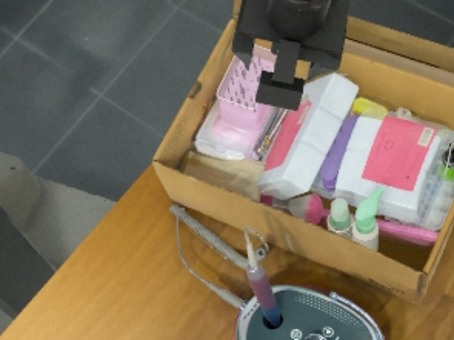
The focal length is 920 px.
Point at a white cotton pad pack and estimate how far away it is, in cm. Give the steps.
Pixel: (408, 160)
Endpoints: (346, 150), (430, 175)
Span in the image = sqrt((430 - 346)^2 + (175 - 150)^2) = 88 px
True span ≈ 9.8 cm
Depth = focal length * true span / span in the image = 920 * 9.8 / 88 = 102.5 cm
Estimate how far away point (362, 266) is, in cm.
103.1
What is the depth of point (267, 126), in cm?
115.5
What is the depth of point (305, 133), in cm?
106.2
